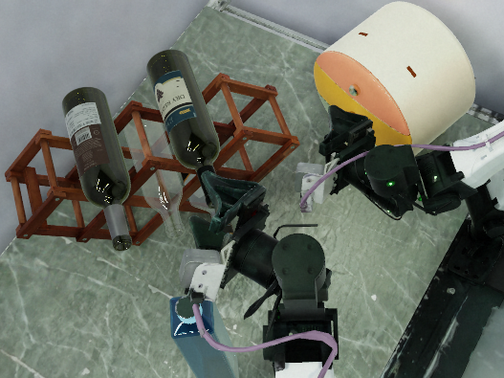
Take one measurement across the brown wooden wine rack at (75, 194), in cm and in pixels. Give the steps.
Actual size: about 18.4 cm
Edge pixels: (43, 129), (63, 236)
Size in pixels = sqrt((63 - 43)^2 + (236 - 129)^2) = 109 px
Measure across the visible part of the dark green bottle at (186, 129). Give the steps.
Actual size: about 7.3 cm
Edge pixels: (168, 136), (211, 120)
Size in pixels = sqrt((211 - 168)^2 + (136 - 120)^2) = 46 px
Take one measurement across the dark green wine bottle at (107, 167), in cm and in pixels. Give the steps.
Actual size: about 7.4 cm
Edge pixels: (78, 175), (125, 163)
Size in pixels = sqrt((125 - 78)^2 + (175 - 163)^2) = 49 px
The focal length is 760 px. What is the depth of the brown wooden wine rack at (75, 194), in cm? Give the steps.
Distance from the camera = focal length * actual size / size in pixels = 760 * 18.4 / 109 = 128.3 cm
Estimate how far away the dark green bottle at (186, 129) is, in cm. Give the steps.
Distance from the camera = focal length * actual size / size in pixels = 760 * 7.3 / 46 = 120.6 cm
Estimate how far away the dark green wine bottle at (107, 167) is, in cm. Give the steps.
Distance from the camera = focal length * actual size / size in pixels = 760 * 7.4 / 49 = 114.8 cm
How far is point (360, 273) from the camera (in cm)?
133.4
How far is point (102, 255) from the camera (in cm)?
138.0
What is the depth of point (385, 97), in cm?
122.2
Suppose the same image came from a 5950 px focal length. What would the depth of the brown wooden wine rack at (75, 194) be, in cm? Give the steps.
Distance from the camera = focal length * actual size / size in pixels = 5950 * 18.4 / 109 = 1004.4 cm
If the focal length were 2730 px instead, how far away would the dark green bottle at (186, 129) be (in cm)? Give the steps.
Distance from the camera = focal length * actual size / size in pixels = 2730 * 7.3 / 46 = 433.2 cm
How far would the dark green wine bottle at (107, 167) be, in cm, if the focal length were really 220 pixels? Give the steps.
Distance from the camera = focal length * actual size / size in pixels = 220 * 7.4 / 49 = 33.2 cm
